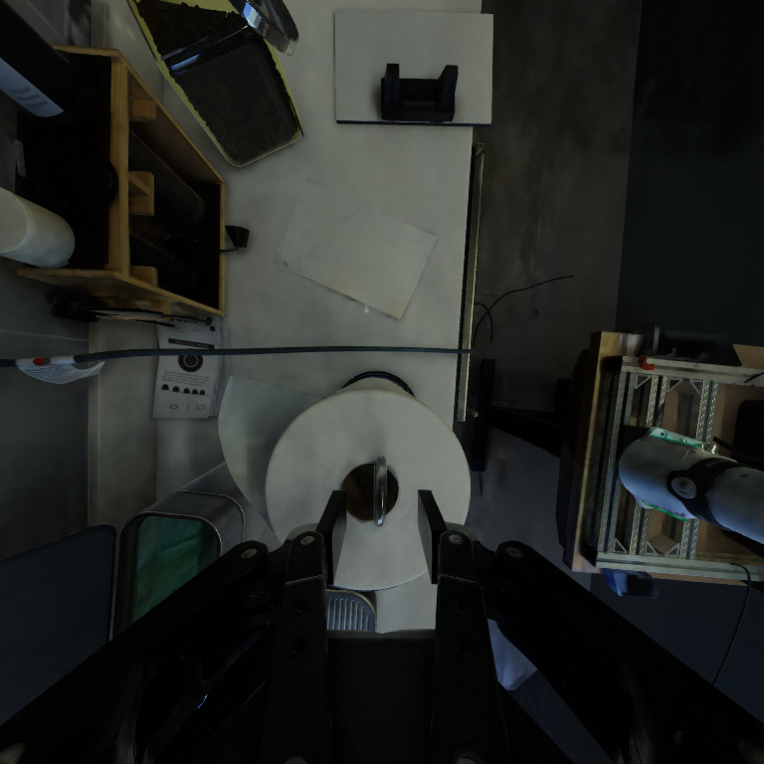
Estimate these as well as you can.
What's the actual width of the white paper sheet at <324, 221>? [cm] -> 17.8 cm
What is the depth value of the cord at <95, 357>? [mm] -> 263 mm
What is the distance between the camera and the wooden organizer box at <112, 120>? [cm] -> 27.5 cm
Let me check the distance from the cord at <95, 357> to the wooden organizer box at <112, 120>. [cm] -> 27.2 cm
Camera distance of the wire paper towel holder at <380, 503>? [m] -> 0.136 m
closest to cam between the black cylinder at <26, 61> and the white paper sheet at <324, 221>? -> The black cylinder
